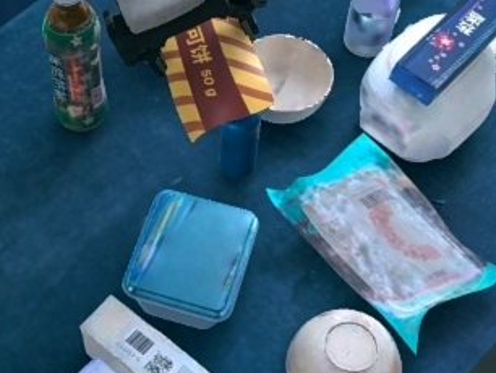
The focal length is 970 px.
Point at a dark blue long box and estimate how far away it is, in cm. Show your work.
Location: (462, 38)
Opposite edges: (436, 25), (472, 61)
Apparent size = sqrt((472 - 436)**2 + (61 - 25)**2) = 51 px
Real size ~ 5.5 cm
Depth = focal length * real size / apparent size = 970 * 5.5 / 51 = 104.6 cm
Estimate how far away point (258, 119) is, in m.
1.052
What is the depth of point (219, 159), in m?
1.125
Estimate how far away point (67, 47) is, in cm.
103.5
